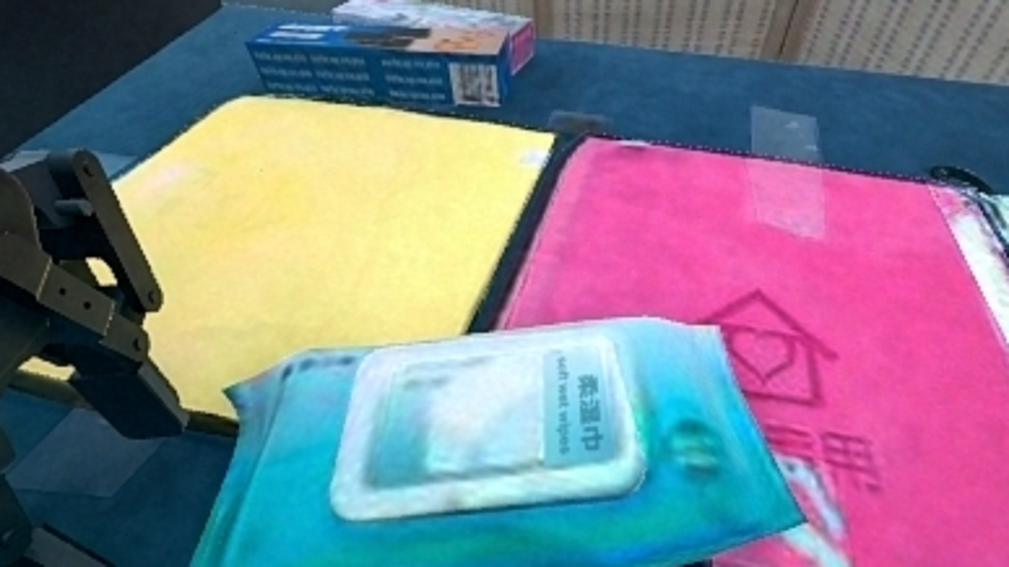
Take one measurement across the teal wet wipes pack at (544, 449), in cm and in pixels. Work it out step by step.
Actual size ≈ 20.6 cm
Endpoints: (213, 506), (751, 415)
Size in pixels = √((751 − 213)² + (506 − 415)²) = 546 px
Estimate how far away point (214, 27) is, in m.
0.548
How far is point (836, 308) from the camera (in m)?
0.274
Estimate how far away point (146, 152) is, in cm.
37.8
